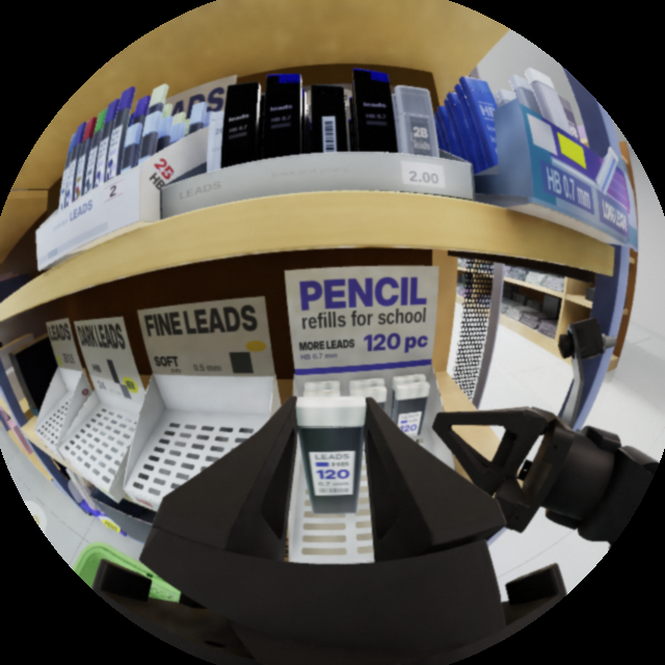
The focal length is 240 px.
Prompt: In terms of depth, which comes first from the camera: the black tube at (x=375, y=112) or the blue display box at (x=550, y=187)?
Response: The blue display box.

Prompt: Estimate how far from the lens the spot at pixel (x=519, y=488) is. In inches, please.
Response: About 3.8in.

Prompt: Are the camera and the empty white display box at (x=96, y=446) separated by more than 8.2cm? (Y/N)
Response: Y.

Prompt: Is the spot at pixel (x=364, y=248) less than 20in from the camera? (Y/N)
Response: Y.

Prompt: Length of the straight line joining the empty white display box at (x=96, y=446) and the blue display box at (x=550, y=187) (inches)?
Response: About 19.8in.

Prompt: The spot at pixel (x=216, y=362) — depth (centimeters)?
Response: About 24.5cm.

